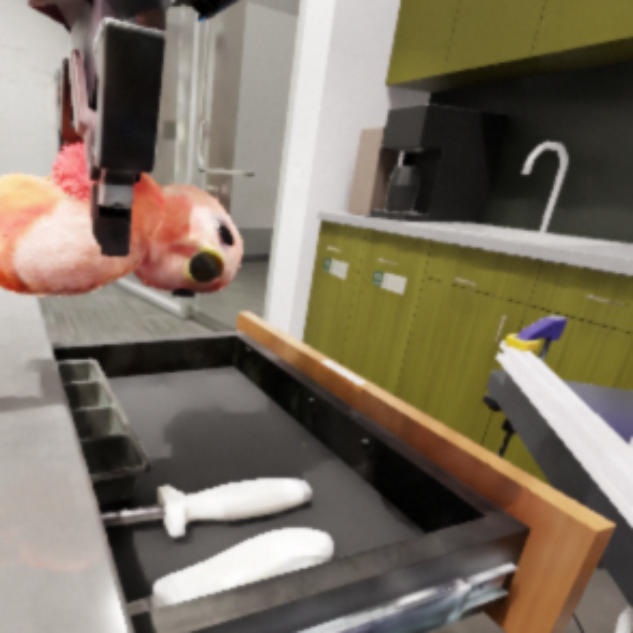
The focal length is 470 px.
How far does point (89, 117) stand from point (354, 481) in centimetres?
38.4

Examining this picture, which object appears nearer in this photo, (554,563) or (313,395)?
(554,563)

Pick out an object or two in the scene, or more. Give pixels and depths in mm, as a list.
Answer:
- white handled sharpening steel (175, 513): 331 mm

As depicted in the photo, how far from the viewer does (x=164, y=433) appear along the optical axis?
479 millimetres

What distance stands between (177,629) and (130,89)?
26.0 cm

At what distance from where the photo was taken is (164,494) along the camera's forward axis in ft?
1.152

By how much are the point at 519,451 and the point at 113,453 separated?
1720 mm

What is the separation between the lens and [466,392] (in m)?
2.001

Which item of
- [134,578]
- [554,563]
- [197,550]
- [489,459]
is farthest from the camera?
[489,459]

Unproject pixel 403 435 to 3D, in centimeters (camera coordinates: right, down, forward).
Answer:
(7.1, 11.5, 45.7)

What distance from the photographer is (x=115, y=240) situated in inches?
9.61

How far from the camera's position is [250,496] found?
0.374 m

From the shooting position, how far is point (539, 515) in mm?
360

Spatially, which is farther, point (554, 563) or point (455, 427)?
point (455, 427)

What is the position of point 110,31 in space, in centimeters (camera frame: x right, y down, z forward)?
(-8.8, -11.7, 19.2)

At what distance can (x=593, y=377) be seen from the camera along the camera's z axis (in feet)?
5.449

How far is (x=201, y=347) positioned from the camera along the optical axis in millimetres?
658

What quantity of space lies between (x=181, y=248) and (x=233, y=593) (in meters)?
0.200
